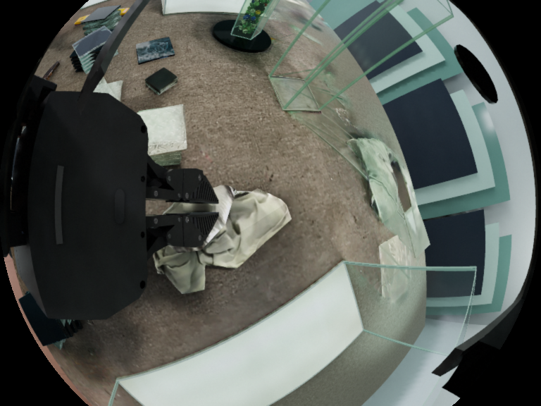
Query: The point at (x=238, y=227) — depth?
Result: Roughly 28.0 cm.
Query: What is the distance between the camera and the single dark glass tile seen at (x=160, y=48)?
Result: Roughly 28.5 cm.
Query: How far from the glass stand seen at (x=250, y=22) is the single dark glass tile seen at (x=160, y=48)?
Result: Roughly 24.1 cm.
